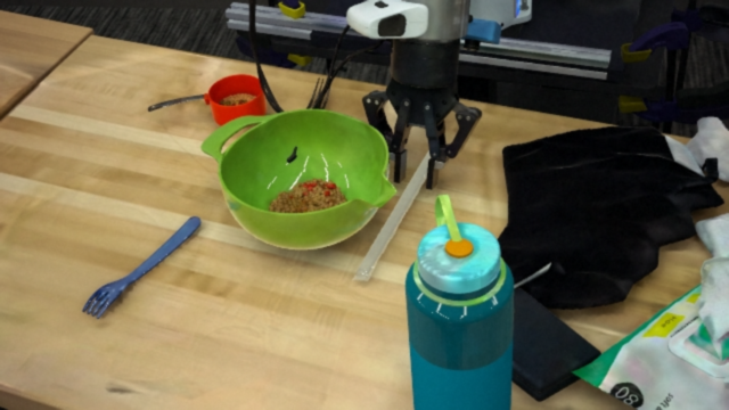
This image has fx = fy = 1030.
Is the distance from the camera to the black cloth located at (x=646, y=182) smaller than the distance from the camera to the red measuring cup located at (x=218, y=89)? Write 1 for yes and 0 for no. 1
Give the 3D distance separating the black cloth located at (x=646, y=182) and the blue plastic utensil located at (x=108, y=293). Approximately 2.0 feet.
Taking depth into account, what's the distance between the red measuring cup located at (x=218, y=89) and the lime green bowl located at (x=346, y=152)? Approximately 0.8 feet.
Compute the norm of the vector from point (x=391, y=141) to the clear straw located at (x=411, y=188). Approximately 0.2 feet.
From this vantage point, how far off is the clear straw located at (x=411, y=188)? Approximately 3.9 feet.
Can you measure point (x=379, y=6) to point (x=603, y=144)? Approximately 1.1 feet.
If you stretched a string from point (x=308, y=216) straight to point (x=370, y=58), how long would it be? Approximately 1.8 feet.
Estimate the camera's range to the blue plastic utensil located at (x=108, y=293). Approximately 3.6 feet.
